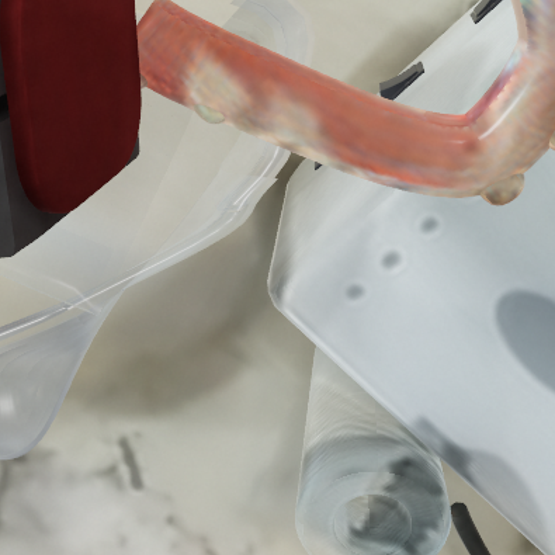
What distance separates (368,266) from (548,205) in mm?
42

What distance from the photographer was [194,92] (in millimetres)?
140

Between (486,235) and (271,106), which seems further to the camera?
(486,235)

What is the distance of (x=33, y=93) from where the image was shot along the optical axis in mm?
110

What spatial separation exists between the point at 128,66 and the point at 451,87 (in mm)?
123

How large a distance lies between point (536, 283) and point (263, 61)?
0.11m

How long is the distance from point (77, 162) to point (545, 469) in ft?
0.55

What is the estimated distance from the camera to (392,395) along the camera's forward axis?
242 millimetres

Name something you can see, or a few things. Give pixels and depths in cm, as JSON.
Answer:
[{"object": "pink denture", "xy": [246, 82], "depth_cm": 13.9}]

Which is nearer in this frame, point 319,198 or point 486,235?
point 486,235

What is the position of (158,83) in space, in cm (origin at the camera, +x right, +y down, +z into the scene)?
(-1.7, -2.7, 14.0)

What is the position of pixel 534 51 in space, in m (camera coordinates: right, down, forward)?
(0.035, -0.031, 0.136)

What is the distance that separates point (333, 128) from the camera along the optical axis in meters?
0.14

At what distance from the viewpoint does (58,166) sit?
117 millimetres

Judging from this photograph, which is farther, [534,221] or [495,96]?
[534,221]

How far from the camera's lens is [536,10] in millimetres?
133

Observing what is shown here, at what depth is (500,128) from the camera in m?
0.14

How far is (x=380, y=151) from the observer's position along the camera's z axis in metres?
0.14
